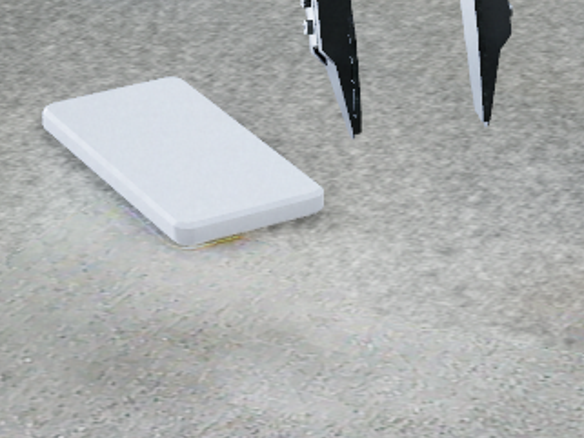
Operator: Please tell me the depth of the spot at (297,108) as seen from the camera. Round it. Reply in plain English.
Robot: The distance from the camera to the spot at (297,108) comes out to 5 feet.
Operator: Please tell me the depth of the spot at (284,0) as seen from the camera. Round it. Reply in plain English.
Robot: The distance from the camera to the spot at (284,0) comes out to 5 feet.
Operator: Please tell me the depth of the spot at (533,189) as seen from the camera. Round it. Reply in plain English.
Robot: The distance from the camera to the spot at (533,189) comes out to 4 feet.
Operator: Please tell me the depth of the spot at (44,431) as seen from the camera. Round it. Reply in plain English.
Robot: The distance from the camera to the spot at (44,431) comes out to 4 feet.
